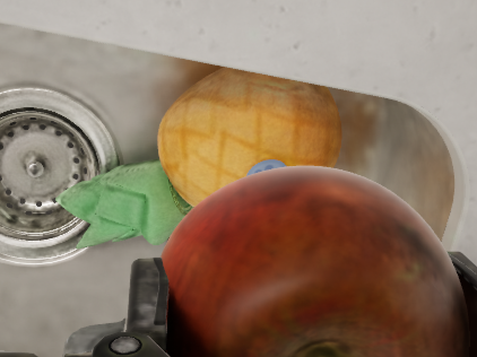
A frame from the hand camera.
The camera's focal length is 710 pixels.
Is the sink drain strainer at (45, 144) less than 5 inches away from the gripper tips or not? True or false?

false

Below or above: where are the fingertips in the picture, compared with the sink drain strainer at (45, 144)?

below

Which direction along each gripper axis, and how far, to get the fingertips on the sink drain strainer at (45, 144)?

4.1 inches to the left, 1.7 inches down, 11.5 inches forward

